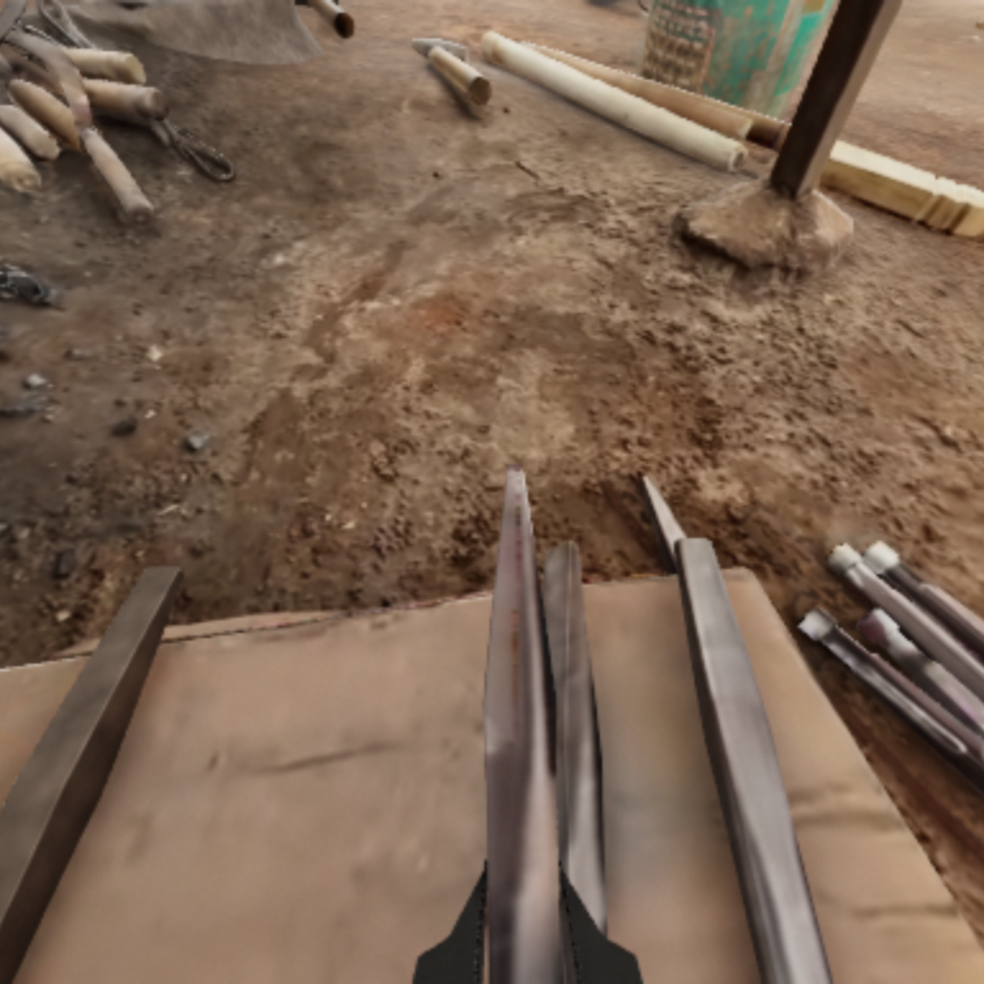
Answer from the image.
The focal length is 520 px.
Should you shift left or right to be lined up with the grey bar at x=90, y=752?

left

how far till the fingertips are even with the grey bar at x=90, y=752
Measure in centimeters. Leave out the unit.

4.2

